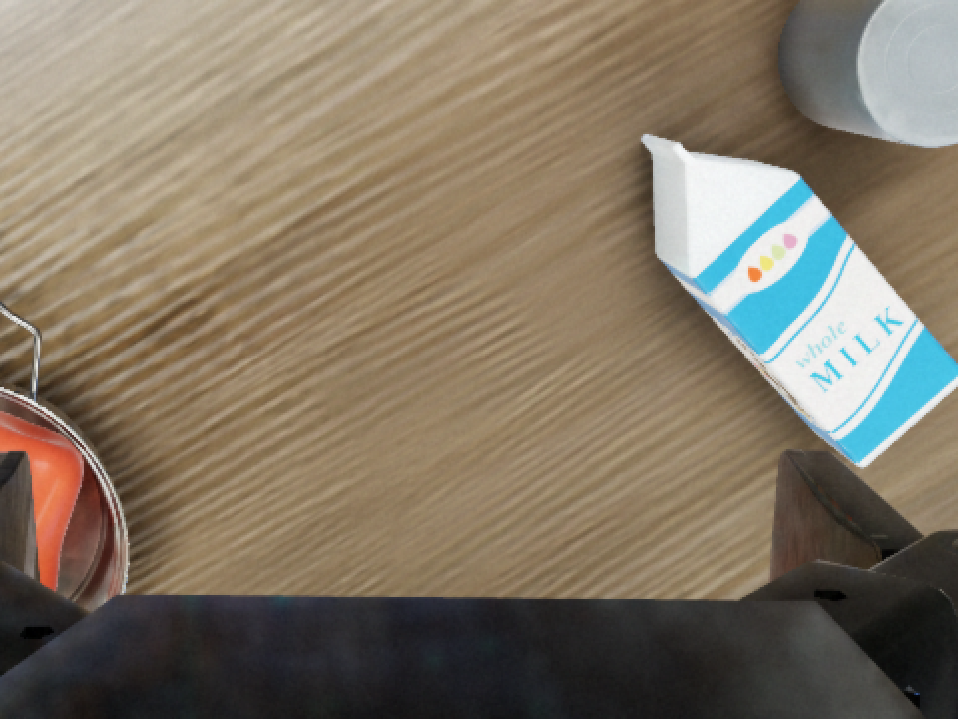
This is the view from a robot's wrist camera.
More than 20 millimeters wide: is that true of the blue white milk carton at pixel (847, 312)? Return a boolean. true
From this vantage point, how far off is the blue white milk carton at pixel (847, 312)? 410 millimeters
